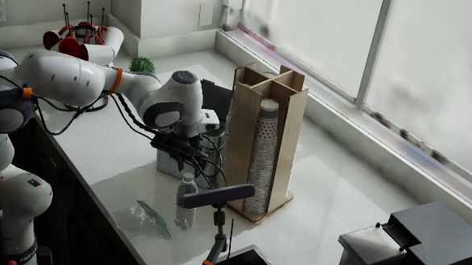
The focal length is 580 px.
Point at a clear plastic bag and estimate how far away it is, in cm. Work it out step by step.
Position in the image: (145, 224)
Endpoints: (112, 215), (163, 219)
Span in pixels = sqrt((163 - 112)**2 + (219 - 215)**2) = 51 px
Physical span ~ 16.3 cm
Depth = focal length * physical span / span in pixels = 580 * 16.3 / 51 = 185.4 cm
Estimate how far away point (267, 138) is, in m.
1.758
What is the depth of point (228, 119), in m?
1.821
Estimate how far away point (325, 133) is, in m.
2.455
